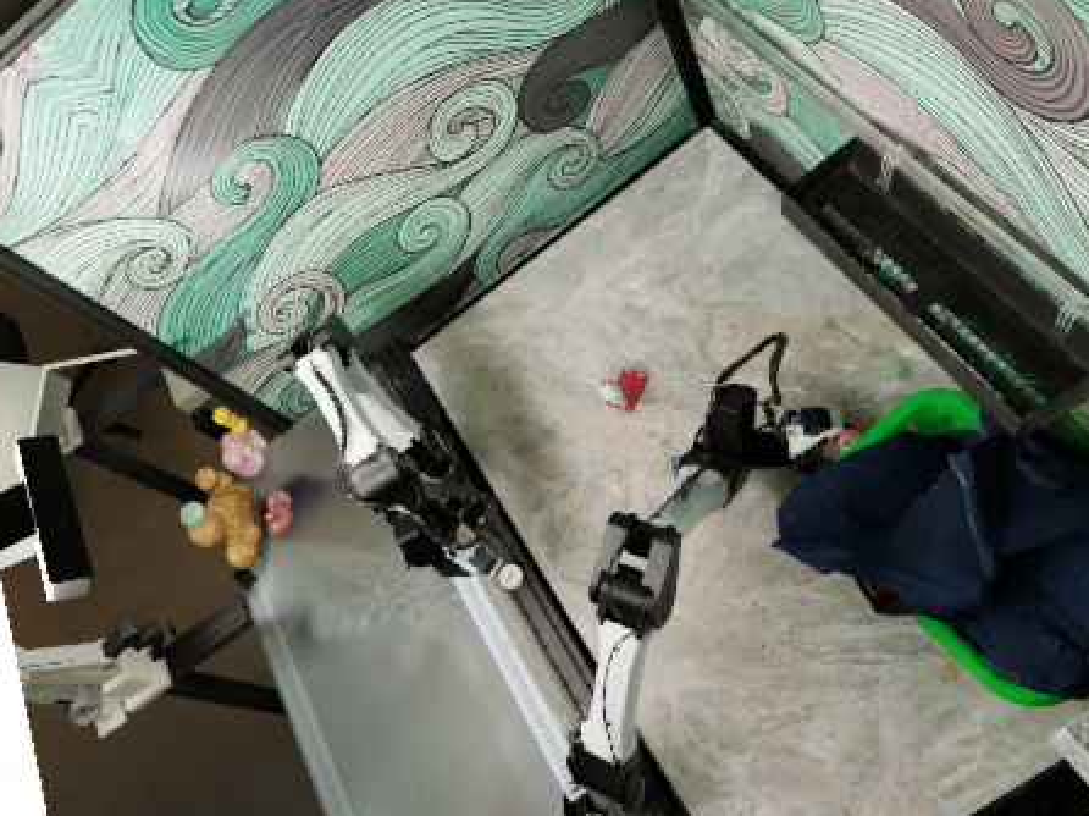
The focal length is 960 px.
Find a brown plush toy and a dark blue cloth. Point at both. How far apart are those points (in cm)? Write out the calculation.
Brown plush toy: pixel (228, 504), depth ≈ 177.9 cm
Dark blue cloth: pixel (1012, 550), depth ≈ 109.0 cm
Difference across the image ≈ 102.7 cm
Depth difference = 177.9 − 109.0 = 68.9 cm
Total distance = √(difference across the image² + depth difference²) = √(102.7² + 68.9²) = 123.7 cm
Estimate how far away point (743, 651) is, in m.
1.386
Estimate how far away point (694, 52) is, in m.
1.648
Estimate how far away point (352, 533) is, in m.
1.770
